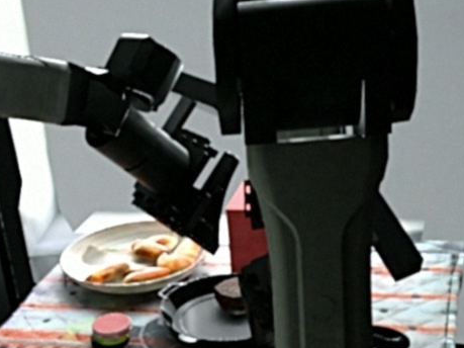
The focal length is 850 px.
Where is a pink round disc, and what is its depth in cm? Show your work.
Position in the image: (117, 328)
Opposite edges: (91, 326), (132, 326)
Size in pixels = 132 − 91 = 41 px
True size ≈ 4.5 cm
Distance from the camera = focal length × true size / size in pixels = 850 × 4.5 / 41 = 93.3 cm
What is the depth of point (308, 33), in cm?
37.7
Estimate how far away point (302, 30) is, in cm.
37.7
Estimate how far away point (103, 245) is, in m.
1.147
